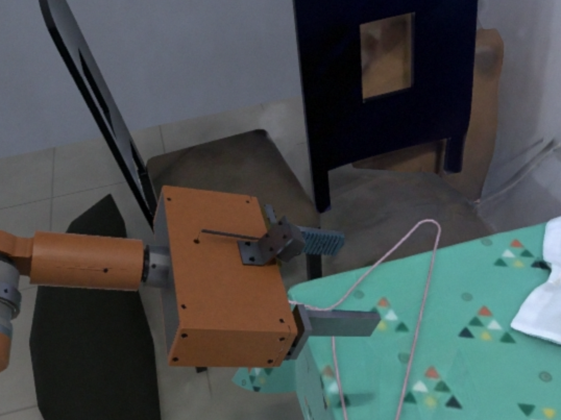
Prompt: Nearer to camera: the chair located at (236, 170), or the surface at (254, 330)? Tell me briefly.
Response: Looks like the surface at (254, 330).

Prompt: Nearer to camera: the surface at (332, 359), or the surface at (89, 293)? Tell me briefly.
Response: Looks like the surface at (332, 359).

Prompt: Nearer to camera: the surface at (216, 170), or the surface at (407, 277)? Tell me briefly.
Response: Looks like the surface at (407, 277).

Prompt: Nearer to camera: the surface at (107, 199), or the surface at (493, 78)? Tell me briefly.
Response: Looks like the surface at (493, 78).

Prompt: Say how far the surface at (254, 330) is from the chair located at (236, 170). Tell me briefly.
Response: Estimated: 1.25 meters.

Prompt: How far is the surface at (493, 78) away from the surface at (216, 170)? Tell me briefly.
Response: They're about 0.79 meters apart.

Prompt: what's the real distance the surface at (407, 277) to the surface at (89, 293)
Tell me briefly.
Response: That's roughly 1.17 meters.

